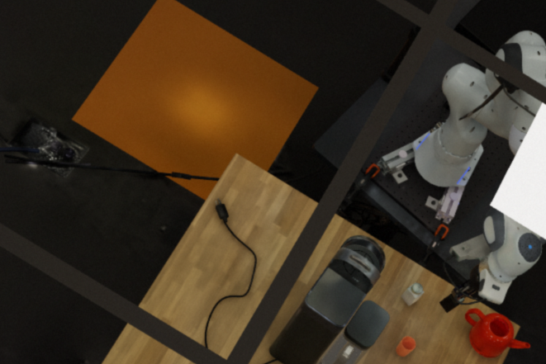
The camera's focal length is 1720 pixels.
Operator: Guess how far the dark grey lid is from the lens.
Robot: It's 13.6 feet away.
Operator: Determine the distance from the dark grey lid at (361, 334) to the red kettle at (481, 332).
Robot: It comes to 1.7 feet.
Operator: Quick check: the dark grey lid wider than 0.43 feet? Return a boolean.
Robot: False
